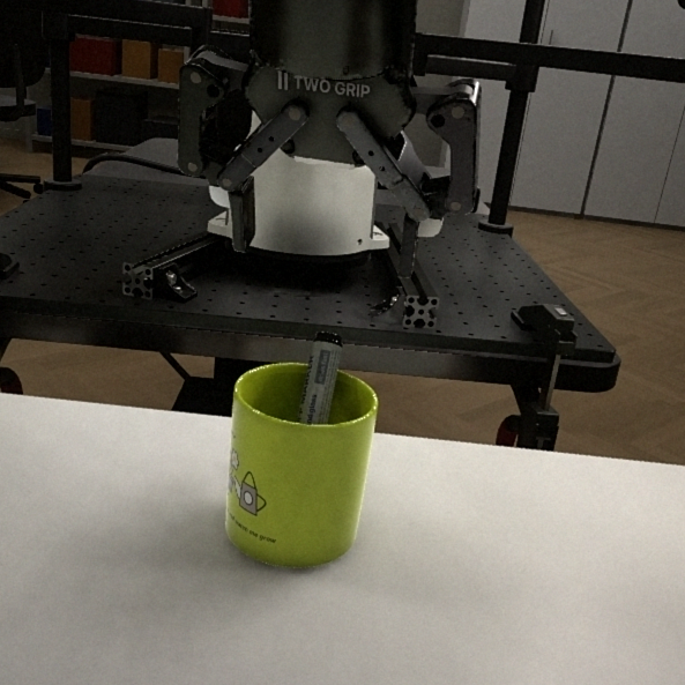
From the lens, the marker at (x=321, y=403) is about 476 millimetres away.
From the green mug at (x=297, y=497) to the marker at (x=321, y=403) it is 62 millimetres.
Seen from the camera, the point at (x=163, y=385) lies at a depth of 2273 millimetres.
In this photo, of the green mug at (x=297, y=497) and the point at (x=309, y=317), the more distant one is the point at (x=309, y=317).
The point at (x=226, y=578) sits 446 millimetres from the camera.
Comparing how far the point at (x=559, y=326) and the point at (x=51, y=387) are from the camera, the farther is the point at (x=51, y=387).
Taking depth into account, the point at (x=363, y=52) and the point at (x=559, y=326) are 393 millimetres apart.
The point at (x=531, y=594) sits 463 millimetres from the camera.
